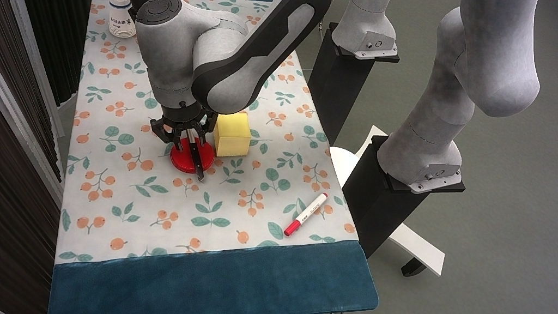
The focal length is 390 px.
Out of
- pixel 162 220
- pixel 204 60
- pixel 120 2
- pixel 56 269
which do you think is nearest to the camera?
pixel 204 60

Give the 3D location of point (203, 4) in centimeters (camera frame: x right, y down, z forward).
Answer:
(-24.2, -49.0, 125.3)

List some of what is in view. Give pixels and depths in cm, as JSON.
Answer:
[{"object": "red capped marker", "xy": [322, 199], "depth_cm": 86.5}]

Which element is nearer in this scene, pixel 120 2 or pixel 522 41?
pixel 522 41

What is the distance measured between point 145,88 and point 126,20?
21.7 centimetres

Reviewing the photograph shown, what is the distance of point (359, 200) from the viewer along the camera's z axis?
3.547 feet

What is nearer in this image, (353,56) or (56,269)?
(56,269)

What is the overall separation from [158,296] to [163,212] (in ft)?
0.551

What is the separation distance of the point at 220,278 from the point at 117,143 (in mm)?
379

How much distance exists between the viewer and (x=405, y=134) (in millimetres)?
895

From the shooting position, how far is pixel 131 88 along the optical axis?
0.969m

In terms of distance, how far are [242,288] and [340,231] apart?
0.803 feet

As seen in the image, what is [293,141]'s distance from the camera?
97.3 cm

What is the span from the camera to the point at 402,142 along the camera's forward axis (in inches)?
35.66

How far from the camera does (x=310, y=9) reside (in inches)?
20.07

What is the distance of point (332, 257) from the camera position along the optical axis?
804 millimetres

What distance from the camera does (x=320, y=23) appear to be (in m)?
2.602

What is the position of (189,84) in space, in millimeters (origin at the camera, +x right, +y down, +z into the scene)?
(-153, -124, 665)
